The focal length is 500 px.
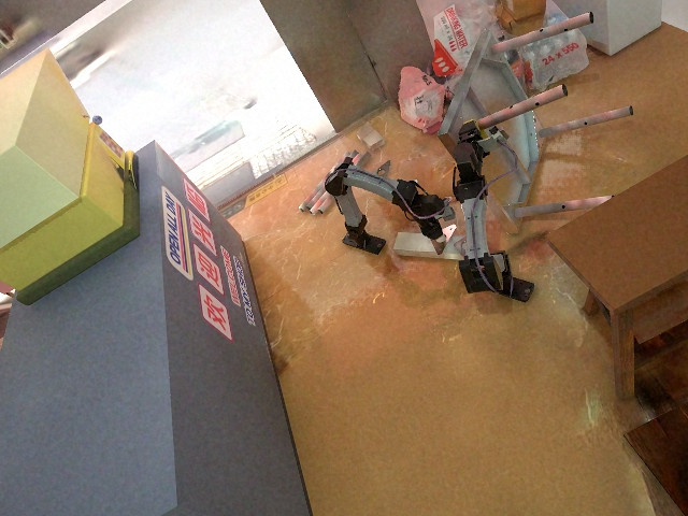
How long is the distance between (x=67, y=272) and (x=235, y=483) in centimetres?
89.8

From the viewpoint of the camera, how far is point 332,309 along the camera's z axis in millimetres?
1946

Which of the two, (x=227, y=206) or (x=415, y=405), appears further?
(x=227, y=206)

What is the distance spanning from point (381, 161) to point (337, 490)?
143.6 centimetres

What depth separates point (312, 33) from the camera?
2.265 m

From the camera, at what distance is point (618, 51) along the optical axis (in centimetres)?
208.3

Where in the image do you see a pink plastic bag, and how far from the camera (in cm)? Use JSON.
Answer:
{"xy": [425, 102], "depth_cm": 226.5}

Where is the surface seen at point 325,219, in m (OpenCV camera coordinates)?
(-0.086, -0.174, 2.273)

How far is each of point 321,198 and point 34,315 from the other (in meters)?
1.235

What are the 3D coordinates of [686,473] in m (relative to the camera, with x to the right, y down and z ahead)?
(0.803, 0.505, 1.169)

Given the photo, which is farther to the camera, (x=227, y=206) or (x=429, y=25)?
(x=227, y=206)

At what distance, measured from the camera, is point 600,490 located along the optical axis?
48.51 inches

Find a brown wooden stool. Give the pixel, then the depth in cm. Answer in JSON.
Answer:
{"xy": [632, 229], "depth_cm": 105.1}

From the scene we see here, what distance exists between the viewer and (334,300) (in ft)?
6.452

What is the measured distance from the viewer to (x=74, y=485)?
1.105m

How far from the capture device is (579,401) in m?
1.370

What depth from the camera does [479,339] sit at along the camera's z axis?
160.5 centimetres

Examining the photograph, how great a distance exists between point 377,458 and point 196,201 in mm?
1236

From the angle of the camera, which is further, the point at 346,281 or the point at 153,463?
the point at 346,281

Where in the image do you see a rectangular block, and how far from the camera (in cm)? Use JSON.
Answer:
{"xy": [362, 133], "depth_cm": 246.6}
